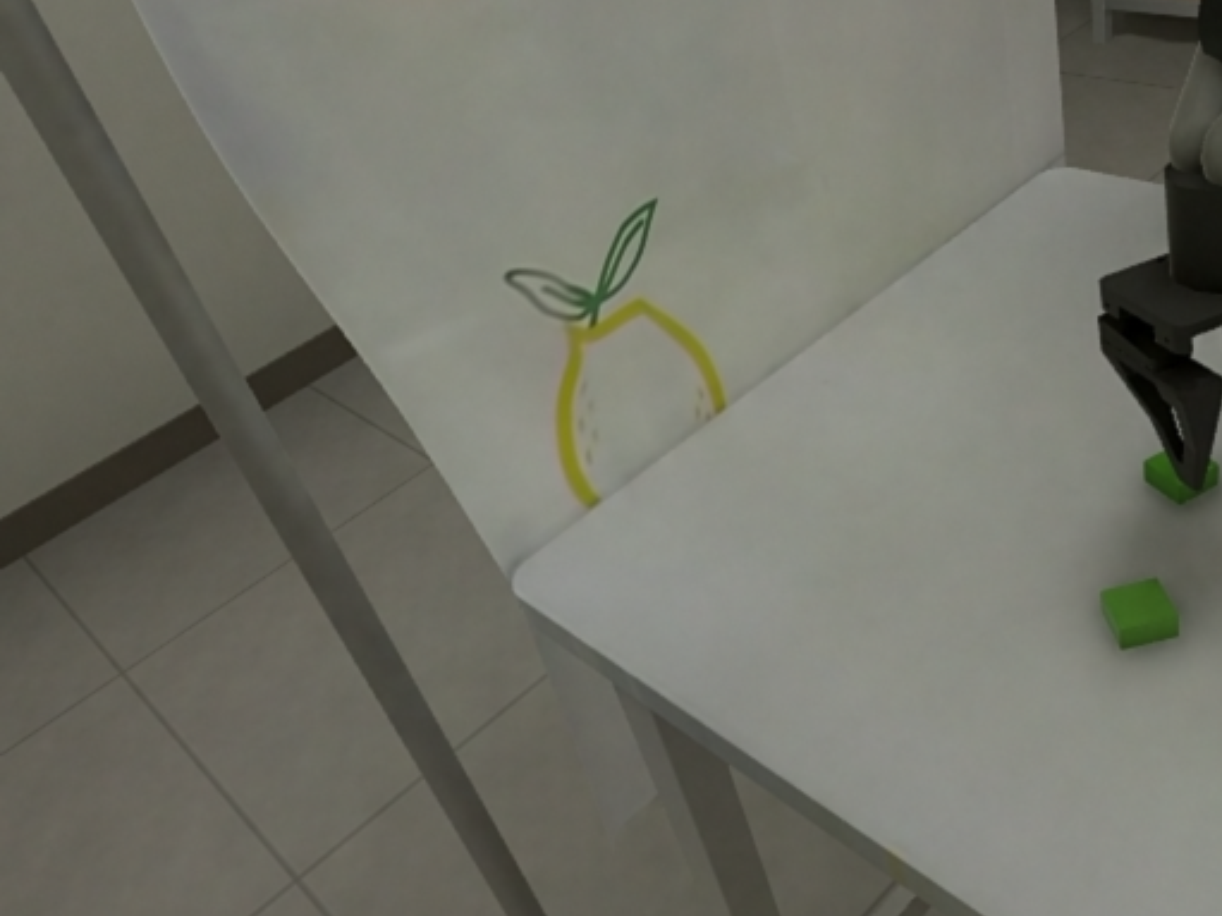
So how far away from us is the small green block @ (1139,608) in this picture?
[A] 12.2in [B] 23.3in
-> [B]
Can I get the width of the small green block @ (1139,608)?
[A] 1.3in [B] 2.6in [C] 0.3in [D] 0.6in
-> [A]
